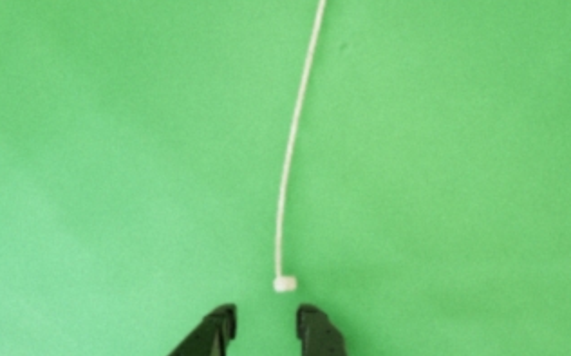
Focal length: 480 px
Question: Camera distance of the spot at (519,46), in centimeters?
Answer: 15.8

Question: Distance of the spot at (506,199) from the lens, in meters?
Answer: 0.161

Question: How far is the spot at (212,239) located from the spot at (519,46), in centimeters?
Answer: 13.4

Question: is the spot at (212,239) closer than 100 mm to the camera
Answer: no

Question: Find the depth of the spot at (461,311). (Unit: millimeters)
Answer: 167

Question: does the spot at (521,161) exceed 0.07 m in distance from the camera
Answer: yes

